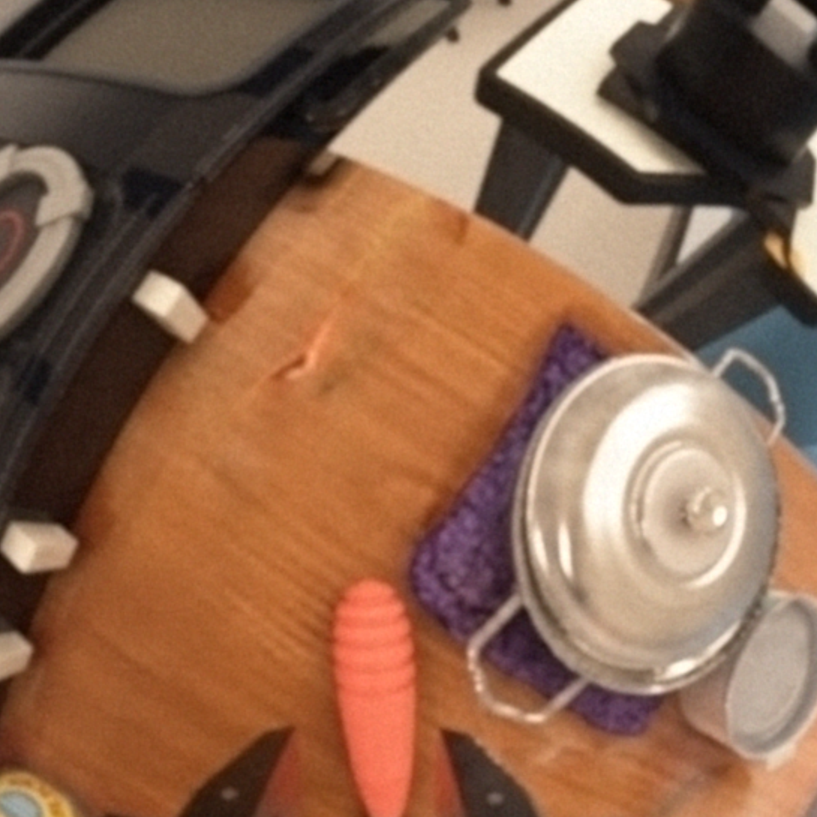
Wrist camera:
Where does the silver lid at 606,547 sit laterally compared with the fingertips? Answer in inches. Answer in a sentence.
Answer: It comes to 2.5 inches right.
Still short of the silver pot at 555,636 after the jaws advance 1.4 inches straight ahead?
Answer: No.
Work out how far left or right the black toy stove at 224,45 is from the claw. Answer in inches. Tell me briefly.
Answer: Looks like 3.0 inches left.
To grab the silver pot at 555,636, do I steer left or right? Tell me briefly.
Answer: Right, I think.
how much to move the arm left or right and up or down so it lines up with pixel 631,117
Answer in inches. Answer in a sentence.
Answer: Adjust 5.6 inches right and 11.0 inches up.
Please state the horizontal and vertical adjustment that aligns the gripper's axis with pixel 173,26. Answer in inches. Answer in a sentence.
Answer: The offset is 4.5 inches left and 13.1 inches up.
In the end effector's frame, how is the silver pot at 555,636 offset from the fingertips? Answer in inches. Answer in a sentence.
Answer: The TCP reaches the silver pot at 555,636 after a tool-frame translation of 2.1 inches right, 1.2 inches up and 0.6 inches forward.
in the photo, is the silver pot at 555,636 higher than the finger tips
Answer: Yes.
